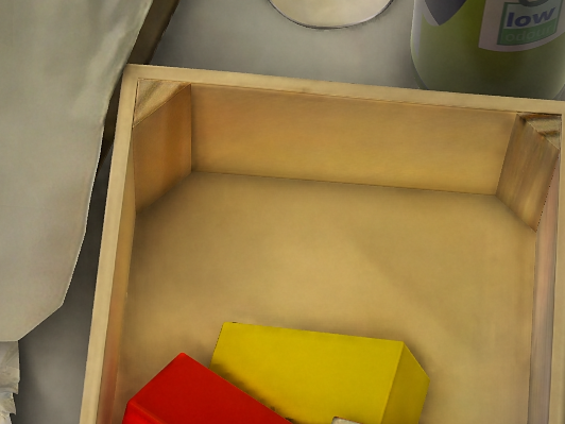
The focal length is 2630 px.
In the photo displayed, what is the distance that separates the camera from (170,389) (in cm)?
74.3

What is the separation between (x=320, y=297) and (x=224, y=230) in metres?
0.036

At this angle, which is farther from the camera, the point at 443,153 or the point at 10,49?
the point at 443,153

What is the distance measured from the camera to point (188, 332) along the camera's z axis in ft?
2.575

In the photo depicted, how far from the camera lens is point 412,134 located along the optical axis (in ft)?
2.535

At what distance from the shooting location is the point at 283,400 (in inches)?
30.09

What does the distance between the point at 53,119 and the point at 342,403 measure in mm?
116

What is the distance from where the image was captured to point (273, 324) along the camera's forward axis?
787 millimetres

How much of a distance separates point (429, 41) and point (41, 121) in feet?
0.404

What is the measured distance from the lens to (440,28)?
77.4cm

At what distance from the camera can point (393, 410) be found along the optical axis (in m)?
0.757

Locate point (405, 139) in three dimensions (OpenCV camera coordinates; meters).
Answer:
(0.036, -0.021, 0.776)

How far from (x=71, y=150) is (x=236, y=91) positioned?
51 mm

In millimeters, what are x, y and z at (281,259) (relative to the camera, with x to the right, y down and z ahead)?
(0, 14, 796)

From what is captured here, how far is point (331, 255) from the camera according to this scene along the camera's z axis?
0.797m

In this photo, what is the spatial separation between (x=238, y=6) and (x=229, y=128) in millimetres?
69

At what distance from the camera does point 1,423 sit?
744mm

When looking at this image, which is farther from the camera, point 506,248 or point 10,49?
point 506,248

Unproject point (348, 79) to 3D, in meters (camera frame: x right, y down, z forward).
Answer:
(0.021, -0.042, 0.826)

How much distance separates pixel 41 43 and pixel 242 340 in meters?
0.110
